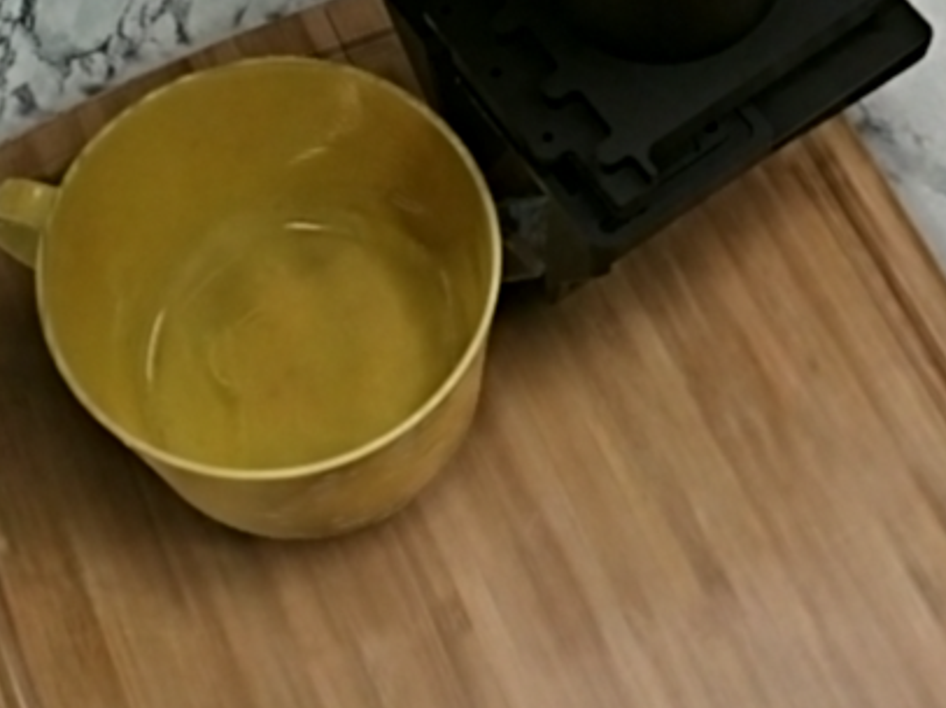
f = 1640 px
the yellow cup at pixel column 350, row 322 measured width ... 4.2 inches.
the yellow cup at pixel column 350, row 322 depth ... 18.1 inches.
